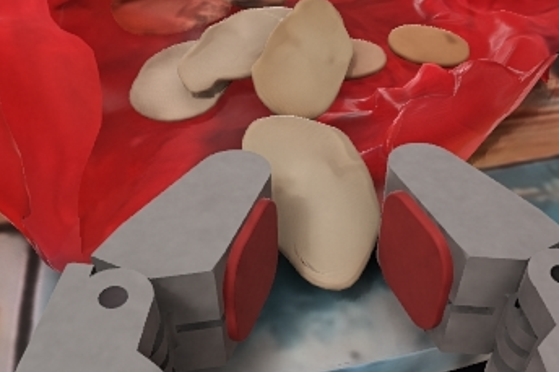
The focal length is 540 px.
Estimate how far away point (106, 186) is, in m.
0.18
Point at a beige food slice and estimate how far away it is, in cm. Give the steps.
Pixel: (309, 69)
Edges: (268, 39), (342, 80)
Size in the image = sqrt((342 - 268)^2 + (80 - 39)^2) = 85 px
Real size: about 3.5 cm
Depth = focal length * real size / size in the image = 540 * 3.5 / 85 = 22.2 cm
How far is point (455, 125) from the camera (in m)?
0.19
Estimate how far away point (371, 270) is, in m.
0.16
